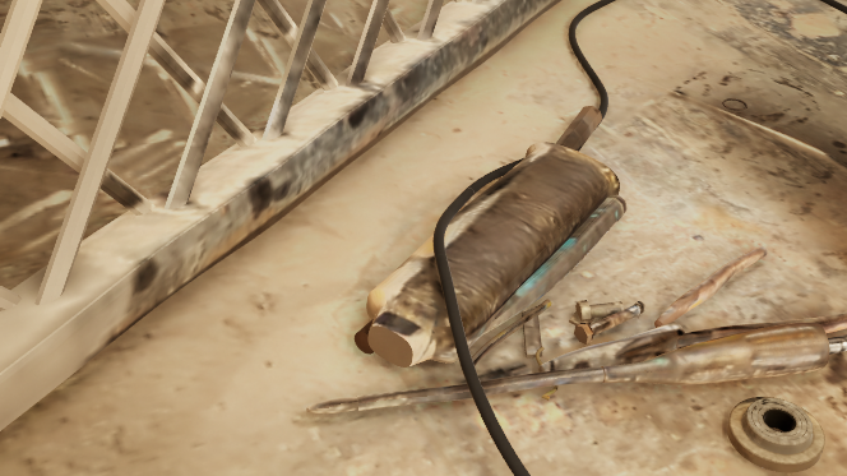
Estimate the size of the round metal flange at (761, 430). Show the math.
Real size ≈ 5.7 cm
Endpoints: (728, 419), (822, 450)
Size in the image = sqrt((822 - 728)^2 + (450 - 419)^2) = 99 px
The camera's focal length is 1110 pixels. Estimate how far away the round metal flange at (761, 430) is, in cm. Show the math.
Depth = focal length * real size / size in the image = 1110 * 5.7 / 99 = 63.9 cm
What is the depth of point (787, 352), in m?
0.710
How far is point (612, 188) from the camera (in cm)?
86.5
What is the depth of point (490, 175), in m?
0.871
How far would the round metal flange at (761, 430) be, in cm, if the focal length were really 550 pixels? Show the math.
Depth = focal length * real size / size in the image = 550 * 5.7 / 99 = 31.7 cm
